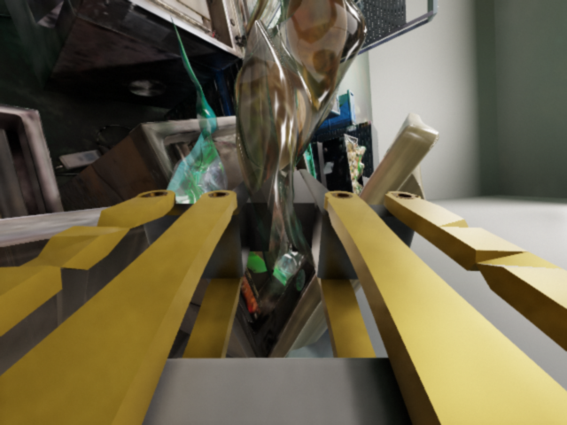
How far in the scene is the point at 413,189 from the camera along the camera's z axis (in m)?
0.195

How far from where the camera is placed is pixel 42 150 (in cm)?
32.5

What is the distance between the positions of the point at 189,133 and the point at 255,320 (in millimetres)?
409

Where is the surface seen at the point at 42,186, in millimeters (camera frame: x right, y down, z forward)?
(-400, -43, 322)

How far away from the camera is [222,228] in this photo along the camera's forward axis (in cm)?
4.3

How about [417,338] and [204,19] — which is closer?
[417,338]

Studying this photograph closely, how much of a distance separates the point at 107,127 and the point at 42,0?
48.3 cm

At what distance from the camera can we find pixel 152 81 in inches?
30.60

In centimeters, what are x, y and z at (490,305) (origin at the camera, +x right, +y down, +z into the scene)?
(70.9, 31.7, 66.6)

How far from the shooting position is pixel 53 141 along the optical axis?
757mm

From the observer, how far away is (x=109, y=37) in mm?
533

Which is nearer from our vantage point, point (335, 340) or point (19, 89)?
point (335, 340)

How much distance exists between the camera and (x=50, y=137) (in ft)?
2.459

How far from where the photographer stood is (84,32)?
50.1 centimetres

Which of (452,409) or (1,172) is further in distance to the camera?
(1,172)

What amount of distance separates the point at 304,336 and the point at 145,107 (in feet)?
4.221

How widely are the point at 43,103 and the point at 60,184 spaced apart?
31.0 centimetres
